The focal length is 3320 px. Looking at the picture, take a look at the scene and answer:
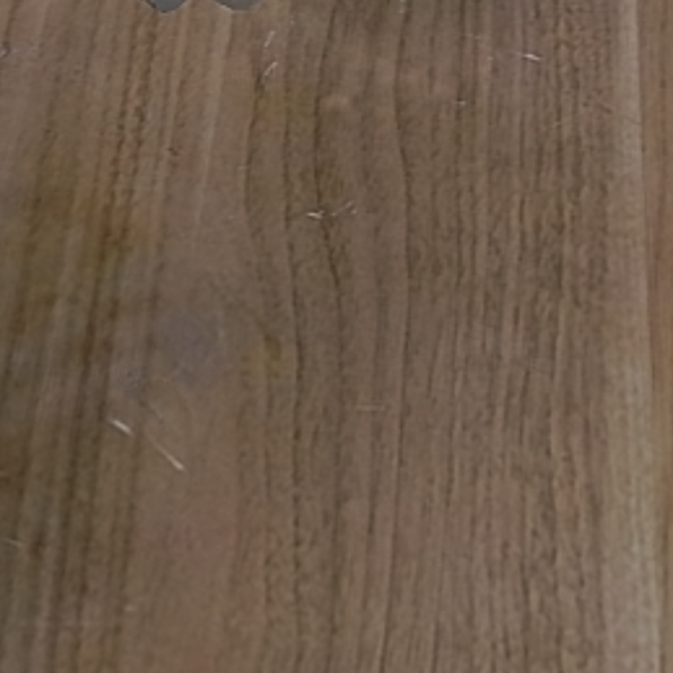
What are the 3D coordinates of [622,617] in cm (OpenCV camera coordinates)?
(5.8, 5.7, 68.0)

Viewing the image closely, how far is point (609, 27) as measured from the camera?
2.861 ft

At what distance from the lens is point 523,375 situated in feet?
2.45

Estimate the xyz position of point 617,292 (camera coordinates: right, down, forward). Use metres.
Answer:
(0.065, -0.010, 0.773)

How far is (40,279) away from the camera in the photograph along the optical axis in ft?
2.54

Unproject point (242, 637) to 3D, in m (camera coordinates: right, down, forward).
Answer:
(-0.019, 0.061, 0.673)

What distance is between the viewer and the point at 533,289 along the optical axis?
77.4cm

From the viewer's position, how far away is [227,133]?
82.7 cm

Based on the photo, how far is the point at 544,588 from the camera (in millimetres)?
687

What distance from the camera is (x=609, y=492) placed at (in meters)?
0.71

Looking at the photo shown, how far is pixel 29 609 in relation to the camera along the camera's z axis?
0.68 metres

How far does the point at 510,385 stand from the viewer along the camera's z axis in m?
0.74
